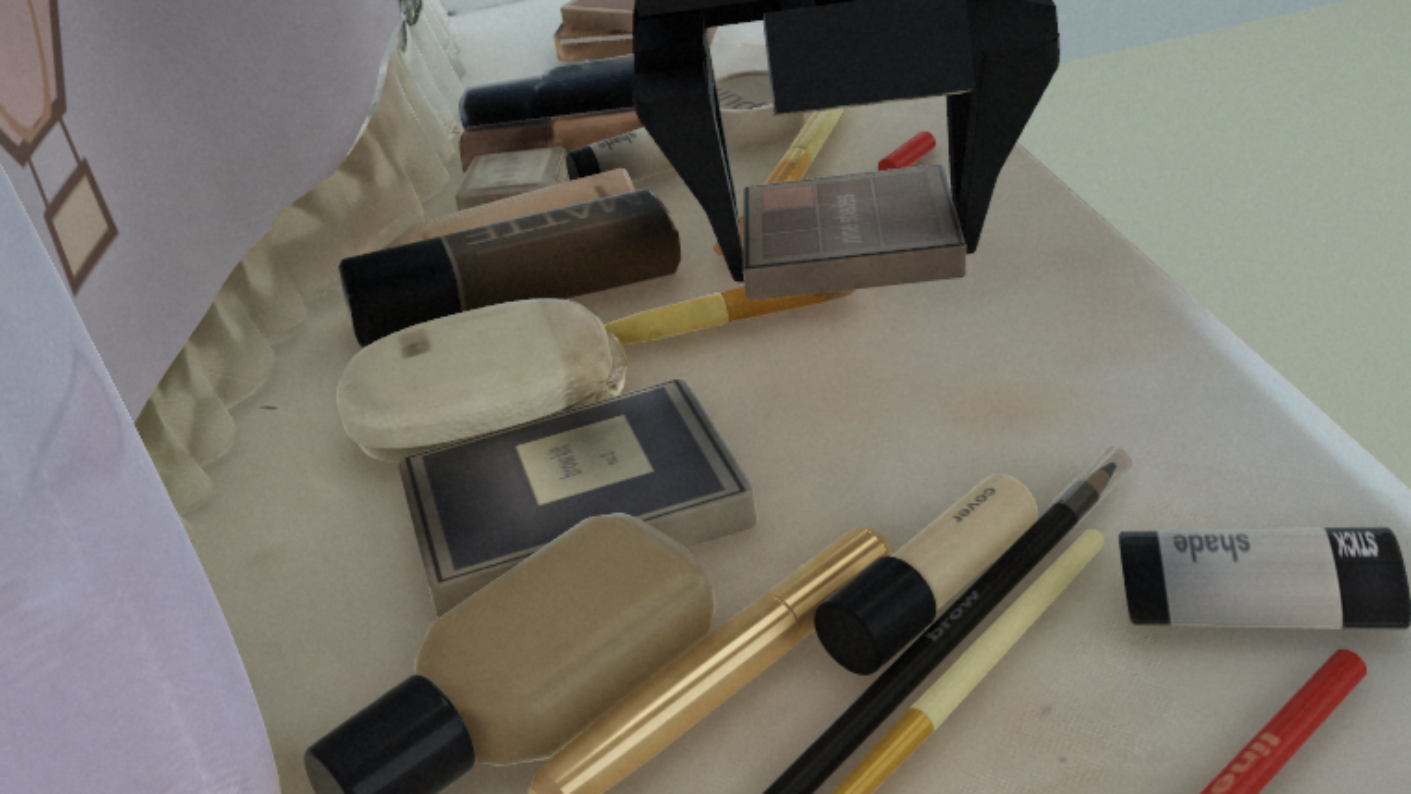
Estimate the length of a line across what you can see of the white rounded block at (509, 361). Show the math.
Real size ≈ 9.1 cm
Endpoints: (340, 413), (608, 332)
Size in the image = √((608 − 340)² + (413 − 332)²) = 280 px
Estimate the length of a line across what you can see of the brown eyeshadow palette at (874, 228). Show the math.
Real size ≈ 6.2 cm
Endpoints: (743, 243), (957, 220)
Size in the image = √((957 − 743)² + (243 − 220)²) = 215 px
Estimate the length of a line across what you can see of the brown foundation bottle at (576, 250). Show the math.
Real size ≈ 8.4 cm
Endpoints: (455, 279), (676, 227)
Size in the image = √((676 − 455)² + (279 − 227)²) = 227 px
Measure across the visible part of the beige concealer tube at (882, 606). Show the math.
Real size ≈ 3.1 cm
Endpoints: (828, 655), (920, 574)
Size in the image = √((920 − 828)² + (655 − 574)²) = 123 px
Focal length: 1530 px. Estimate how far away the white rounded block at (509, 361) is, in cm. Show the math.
Distance from the camera = focal length × real size / size in the image = 1530 × 9.1 / 280 = 49.7 cm
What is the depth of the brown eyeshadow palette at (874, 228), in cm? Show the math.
Distance from the camera = focal length × real size / size in the image = 1530 × 6.2 / 215 = 44.1 cm
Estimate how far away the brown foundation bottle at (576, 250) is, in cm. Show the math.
Distance from the camera = focal length × real size / size in the image = 1530 × 8.4 / 227 = 56.6 cm
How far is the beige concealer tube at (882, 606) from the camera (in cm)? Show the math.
Distance from the camera = focal length × real size / size in the image = 1530 × 3.1 / 123 = 38.6 cm
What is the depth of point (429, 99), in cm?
73.1
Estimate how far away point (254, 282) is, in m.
0.58
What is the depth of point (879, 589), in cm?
37.9
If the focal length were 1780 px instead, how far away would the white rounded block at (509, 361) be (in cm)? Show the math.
Distance from the camera = focal length × real size / size in the image = 1780 × 9.1 / 280 = 57.9 cm
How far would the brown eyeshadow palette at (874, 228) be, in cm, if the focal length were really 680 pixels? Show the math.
Distance from the camera = focal length × real size / size in the image = 680 × 6.2 / 215 = 19.6 cm
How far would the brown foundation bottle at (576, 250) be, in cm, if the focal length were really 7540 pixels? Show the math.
Distance from the camera = focal length × real size / size in the image = 7540 × 8.4 / 227 = 279.0 cm
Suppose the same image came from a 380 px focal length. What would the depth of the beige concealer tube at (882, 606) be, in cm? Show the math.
Distance from the camera = focal length × real size / size in the image = 380 × 3.1 / 123 = 9.6 cm
